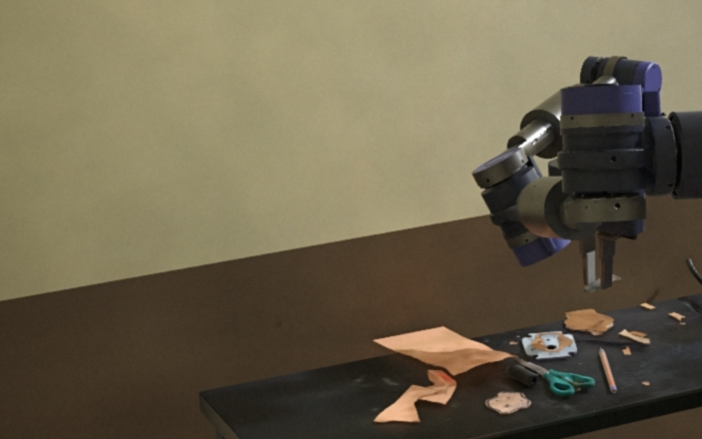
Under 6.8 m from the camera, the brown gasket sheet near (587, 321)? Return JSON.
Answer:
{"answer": true}
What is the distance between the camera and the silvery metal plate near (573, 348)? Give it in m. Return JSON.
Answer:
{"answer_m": 3.53}
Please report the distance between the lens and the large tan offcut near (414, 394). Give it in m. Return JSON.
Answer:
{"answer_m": 3.39}
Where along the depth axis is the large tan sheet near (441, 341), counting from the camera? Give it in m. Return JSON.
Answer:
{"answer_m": 3.58}
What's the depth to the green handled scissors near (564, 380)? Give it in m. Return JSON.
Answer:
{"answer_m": 3.41}
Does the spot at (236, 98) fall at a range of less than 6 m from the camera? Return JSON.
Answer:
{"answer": true}
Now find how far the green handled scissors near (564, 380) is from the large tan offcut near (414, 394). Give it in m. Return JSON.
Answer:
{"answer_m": 0.22}
